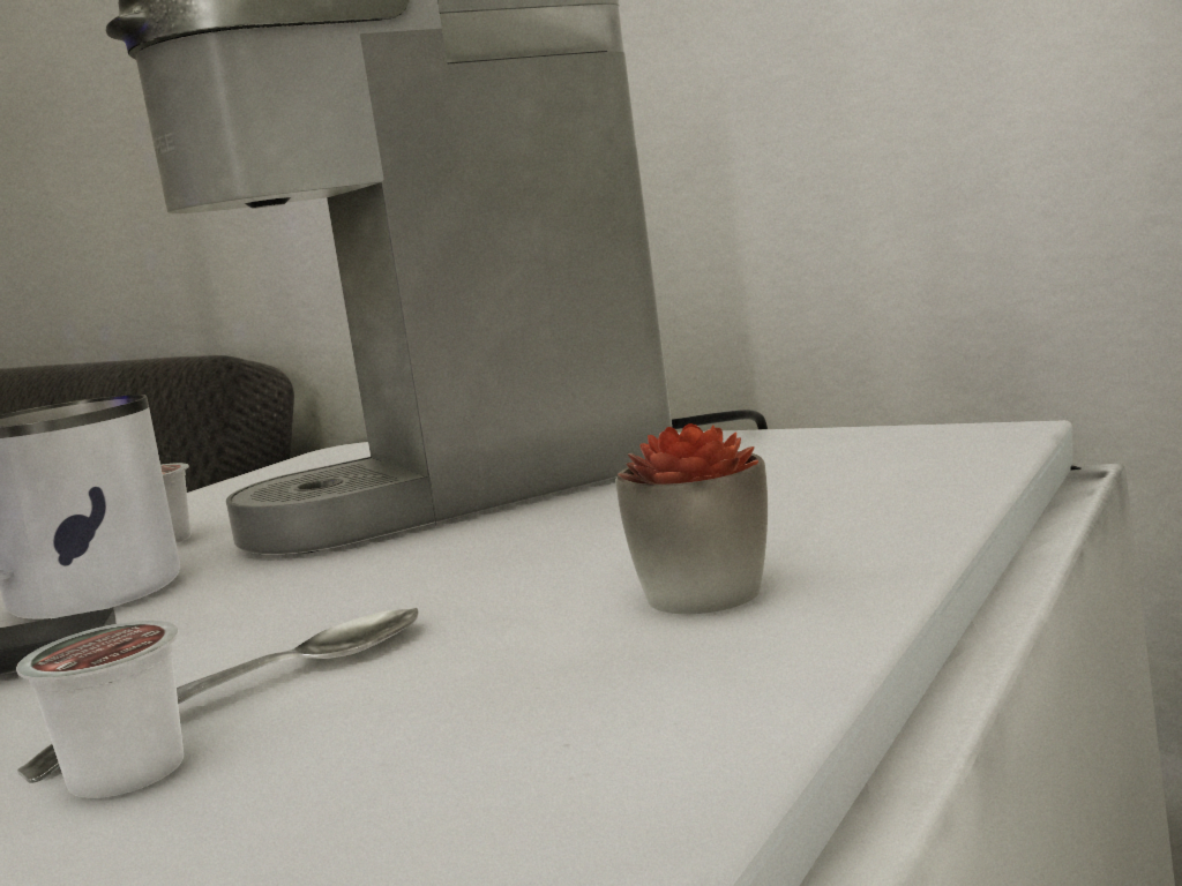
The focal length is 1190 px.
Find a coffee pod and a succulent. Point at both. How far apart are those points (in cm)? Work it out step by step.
Coffee pod: pixel (128, 727), depth ~ 37.5 cm
Succulent: pixel (696, 516), depth ~ 45.7 cm
Gap across the image ~ 19.6 cm
Depth gap = 45.7 - 37.5 = 8.2 cm
Distance = sqrt(gap across the image**2 + depth gap**2) = sqrt(19.6**2 + 8.2**2) = 21.2 cm
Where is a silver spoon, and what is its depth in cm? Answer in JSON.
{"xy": [350, 637], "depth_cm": 49.4}
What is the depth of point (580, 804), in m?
0.332
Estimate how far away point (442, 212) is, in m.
0.660
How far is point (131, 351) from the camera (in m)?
1.454
